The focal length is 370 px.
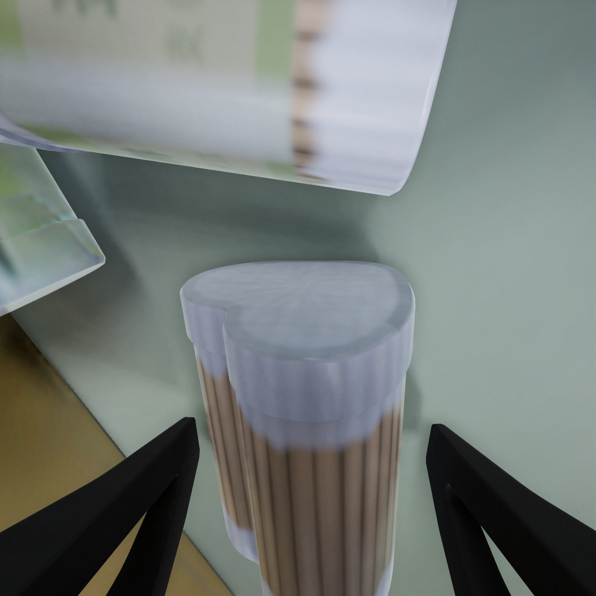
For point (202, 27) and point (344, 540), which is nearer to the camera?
point (202, 27)

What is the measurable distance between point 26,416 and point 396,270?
0.119 meters

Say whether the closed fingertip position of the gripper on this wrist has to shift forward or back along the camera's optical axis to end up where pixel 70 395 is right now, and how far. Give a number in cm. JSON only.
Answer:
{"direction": "forward", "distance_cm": 2.4}

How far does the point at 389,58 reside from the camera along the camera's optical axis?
0.127 ft

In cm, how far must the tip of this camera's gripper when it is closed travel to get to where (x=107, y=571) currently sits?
8.2

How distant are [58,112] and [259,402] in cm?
4.9

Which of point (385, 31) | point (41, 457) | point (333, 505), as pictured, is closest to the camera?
point (385, 31)

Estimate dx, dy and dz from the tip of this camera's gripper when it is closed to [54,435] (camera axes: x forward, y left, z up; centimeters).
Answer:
(1.6, 8.2, -0.5)

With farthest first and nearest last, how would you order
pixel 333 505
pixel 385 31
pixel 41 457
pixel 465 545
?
pixel 41 457 > pixel 465 545 > pixel 333 505 > pixel 385 31

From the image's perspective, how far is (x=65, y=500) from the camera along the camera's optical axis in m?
0.064

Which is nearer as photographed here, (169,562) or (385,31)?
(385,31)

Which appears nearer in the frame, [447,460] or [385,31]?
[385,31]

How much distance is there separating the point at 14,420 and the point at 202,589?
3.80 inches

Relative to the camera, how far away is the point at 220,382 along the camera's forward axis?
0.080 metres

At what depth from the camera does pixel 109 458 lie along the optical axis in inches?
5.24

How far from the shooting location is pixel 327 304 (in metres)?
0.069

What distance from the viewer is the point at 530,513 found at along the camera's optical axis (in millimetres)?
61

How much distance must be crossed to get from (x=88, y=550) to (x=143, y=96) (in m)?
0.066

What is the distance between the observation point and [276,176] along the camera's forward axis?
6.0cm

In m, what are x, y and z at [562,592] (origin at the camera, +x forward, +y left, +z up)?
(0.051, -0.036, -0.040)

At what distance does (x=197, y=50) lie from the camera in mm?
42

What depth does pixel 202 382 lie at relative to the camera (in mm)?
86

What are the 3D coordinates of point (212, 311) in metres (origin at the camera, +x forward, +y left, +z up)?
(0.072, 0.017, -0.003)

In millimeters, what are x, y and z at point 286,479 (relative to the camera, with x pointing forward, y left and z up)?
(62, 2, -30)

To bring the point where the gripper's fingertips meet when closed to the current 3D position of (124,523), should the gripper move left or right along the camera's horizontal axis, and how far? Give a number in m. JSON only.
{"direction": "left", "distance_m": 0.035}

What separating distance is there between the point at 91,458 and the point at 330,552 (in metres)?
0.098
